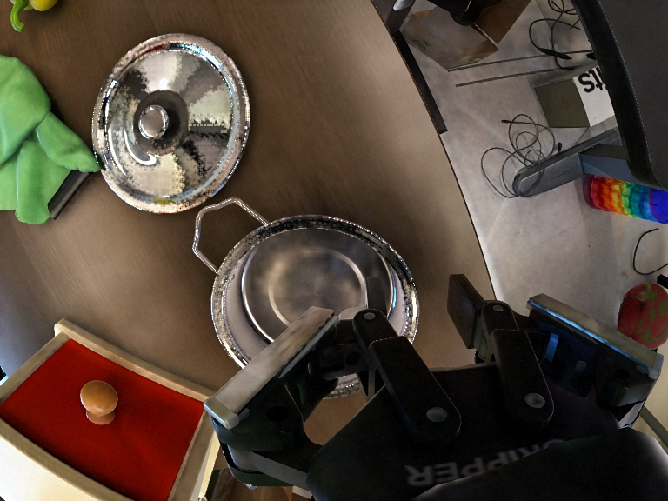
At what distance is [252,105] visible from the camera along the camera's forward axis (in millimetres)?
155

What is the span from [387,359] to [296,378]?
2.8cm

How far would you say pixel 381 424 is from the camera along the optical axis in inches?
2.95

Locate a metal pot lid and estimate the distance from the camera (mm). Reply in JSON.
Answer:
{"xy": [174, 85], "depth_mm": 148}

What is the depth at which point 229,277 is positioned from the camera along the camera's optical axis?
0.151 m

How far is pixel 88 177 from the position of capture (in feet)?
0.517

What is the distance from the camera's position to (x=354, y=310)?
0.139m

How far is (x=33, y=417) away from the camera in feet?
0.394

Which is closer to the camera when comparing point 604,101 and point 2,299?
point 2,299

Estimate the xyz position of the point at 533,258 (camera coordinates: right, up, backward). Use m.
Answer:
(0.603, -0.025, -0.906)

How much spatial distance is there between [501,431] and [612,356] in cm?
5.2

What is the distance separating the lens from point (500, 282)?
3.051 feet

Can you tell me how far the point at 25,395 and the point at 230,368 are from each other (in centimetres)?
13.7

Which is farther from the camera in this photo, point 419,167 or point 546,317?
point 419,167

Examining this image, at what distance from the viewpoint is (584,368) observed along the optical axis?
0.324 ft

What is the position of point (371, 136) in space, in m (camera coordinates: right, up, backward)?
(0.019, 0.056, -0.160)

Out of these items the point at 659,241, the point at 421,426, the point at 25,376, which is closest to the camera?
the point at 421,426

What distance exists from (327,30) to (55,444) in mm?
257
